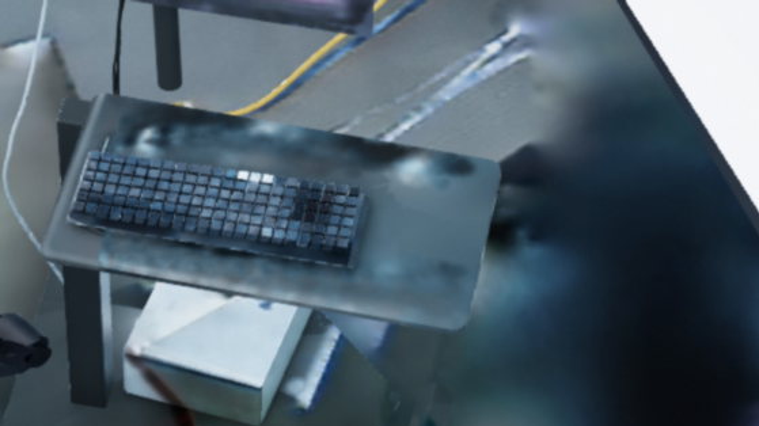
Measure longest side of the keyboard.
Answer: 1.4 feet
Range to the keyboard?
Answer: 14.2 feet
